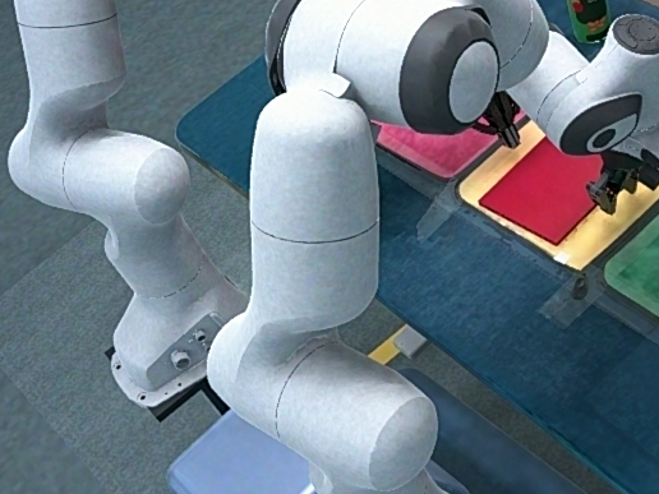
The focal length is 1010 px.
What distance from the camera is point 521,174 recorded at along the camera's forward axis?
1.520 m

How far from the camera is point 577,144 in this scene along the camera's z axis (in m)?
1.147

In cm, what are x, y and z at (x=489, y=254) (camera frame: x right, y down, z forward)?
(23.4, 1.1, 146.0)

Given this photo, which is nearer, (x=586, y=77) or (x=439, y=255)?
(x=586, y=77)

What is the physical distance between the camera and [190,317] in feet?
4.718

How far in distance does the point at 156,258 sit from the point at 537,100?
53.7 centimetres

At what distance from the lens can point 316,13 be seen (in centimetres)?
85.6

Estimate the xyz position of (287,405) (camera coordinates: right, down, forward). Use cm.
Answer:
(-3.7, 14.3, 92.2)

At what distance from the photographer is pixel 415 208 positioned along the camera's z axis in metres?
1.569

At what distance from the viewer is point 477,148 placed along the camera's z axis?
1.601 m

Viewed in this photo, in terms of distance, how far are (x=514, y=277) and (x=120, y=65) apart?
59.6 cm

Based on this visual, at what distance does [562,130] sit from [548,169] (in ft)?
1.223

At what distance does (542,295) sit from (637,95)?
0.349m

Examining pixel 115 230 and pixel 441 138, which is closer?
pixel 115 230

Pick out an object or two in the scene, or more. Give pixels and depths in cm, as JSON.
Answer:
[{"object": "yellow mat", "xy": [598, 268], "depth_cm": 137.1}]

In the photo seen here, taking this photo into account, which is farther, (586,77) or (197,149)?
(197,149)

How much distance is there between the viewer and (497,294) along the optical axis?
1.408 metres

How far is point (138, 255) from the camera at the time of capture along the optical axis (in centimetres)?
134.2
